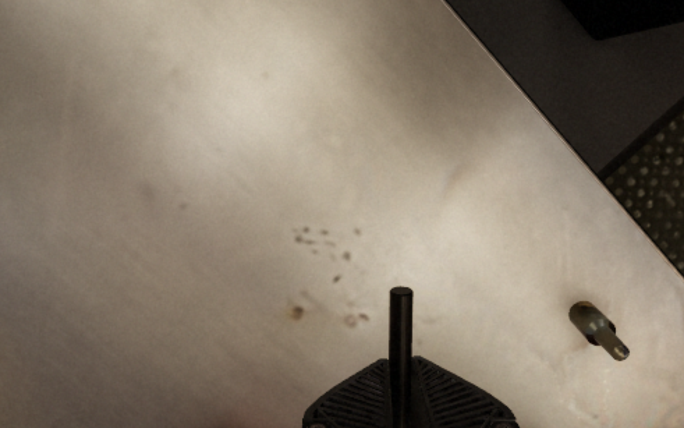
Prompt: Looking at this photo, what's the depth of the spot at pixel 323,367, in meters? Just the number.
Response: 0.276

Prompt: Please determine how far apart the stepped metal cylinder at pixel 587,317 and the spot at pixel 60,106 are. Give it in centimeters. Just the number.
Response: 28.1

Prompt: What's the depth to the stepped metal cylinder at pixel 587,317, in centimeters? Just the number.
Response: 24.4

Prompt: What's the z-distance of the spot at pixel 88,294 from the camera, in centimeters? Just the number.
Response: 27.2

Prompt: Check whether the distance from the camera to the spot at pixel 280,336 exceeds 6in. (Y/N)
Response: Y

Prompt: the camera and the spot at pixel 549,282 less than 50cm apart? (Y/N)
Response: Y

